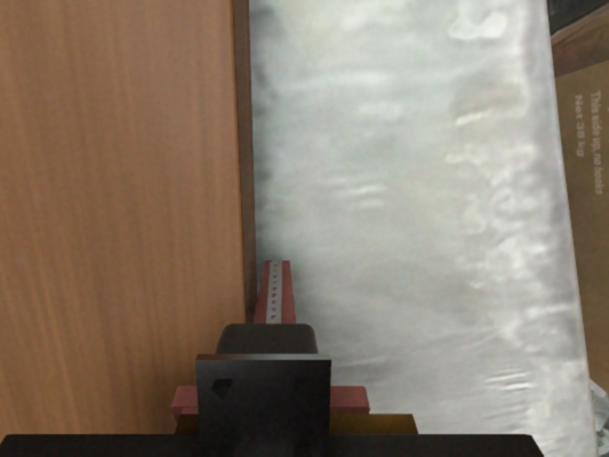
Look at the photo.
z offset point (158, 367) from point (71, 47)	30 mm
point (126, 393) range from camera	121 mm
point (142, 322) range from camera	114 mm
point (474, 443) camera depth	78 mm
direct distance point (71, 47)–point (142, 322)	99 mm
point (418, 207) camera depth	161 mm
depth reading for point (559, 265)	175 mm
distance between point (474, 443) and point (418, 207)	107 mm
